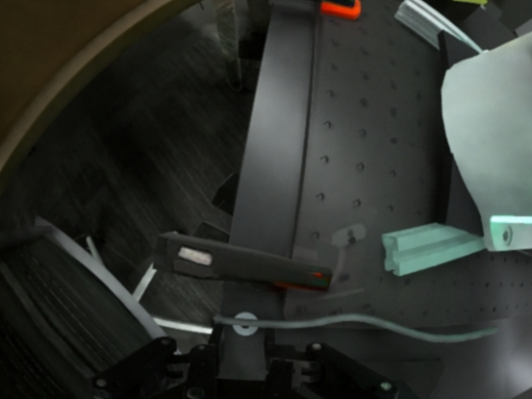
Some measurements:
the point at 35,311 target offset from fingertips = 350 millimetres left, 59 millimetres down and 105 millimetres forward
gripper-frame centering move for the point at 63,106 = 248 millimetres left and 239 millimetres up
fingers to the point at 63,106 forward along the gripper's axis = 65 millimetres
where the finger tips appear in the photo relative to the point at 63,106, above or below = below
